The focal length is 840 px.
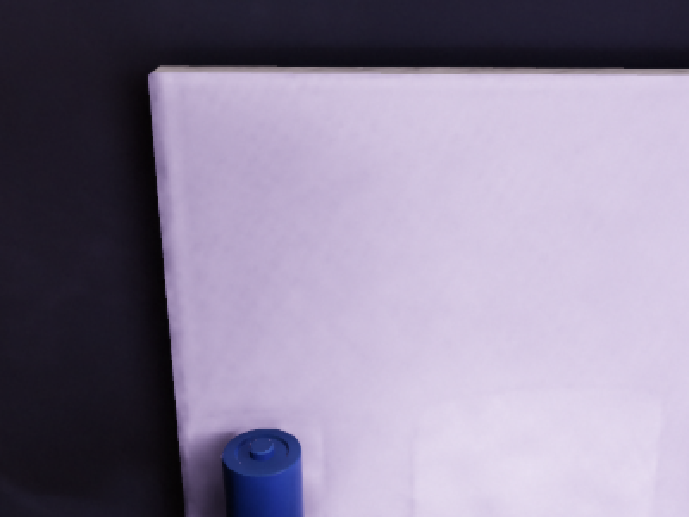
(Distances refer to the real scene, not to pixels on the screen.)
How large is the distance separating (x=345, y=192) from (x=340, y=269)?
0.047 ft

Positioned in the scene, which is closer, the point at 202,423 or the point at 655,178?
the point at 655,178

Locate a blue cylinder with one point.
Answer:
(274, 455)

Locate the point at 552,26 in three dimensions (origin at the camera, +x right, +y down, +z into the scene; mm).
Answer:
(34, -38, 137)

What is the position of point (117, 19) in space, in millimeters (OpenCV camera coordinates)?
(-38, -40, 139)

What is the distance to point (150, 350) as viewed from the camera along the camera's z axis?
163 millimetres

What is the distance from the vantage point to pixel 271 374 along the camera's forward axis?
0.156 meters

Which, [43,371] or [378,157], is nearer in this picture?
[378,157]

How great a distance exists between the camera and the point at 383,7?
0.448 feet

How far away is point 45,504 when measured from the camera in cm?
17.7

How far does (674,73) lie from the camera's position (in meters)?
0.135

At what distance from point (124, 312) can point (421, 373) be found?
0.186 feet

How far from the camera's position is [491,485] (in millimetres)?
164

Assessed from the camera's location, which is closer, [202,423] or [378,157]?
[378,157]

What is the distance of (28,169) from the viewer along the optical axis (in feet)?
0.490

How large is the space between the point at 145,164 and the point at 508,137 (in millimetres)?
63

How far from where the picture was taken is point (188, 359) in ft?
0.510

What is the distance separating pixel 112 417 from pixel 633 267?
103mm
